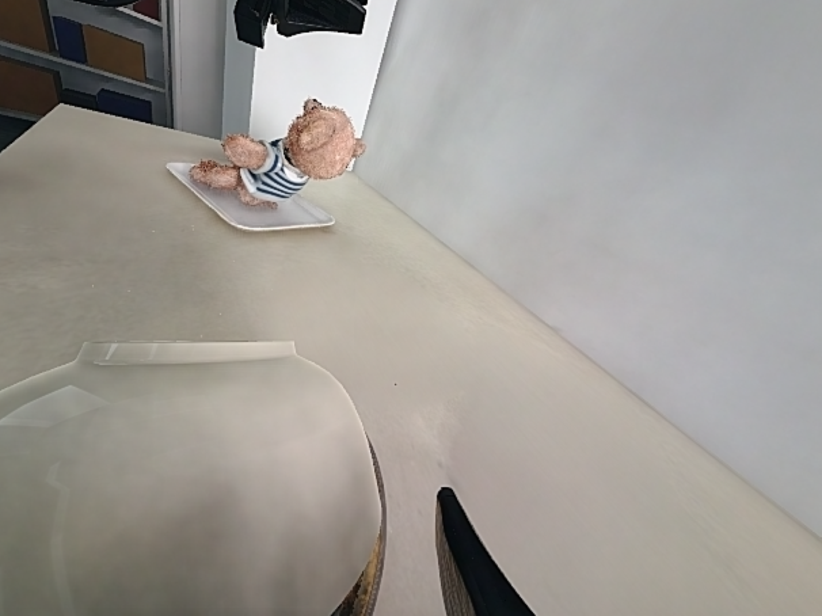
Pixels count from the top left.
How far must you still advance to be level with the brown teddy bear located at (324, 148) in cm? 34.7
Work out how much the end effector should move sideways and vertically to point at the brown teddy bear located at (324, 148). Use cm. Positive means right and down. [-9.2, -23.7]
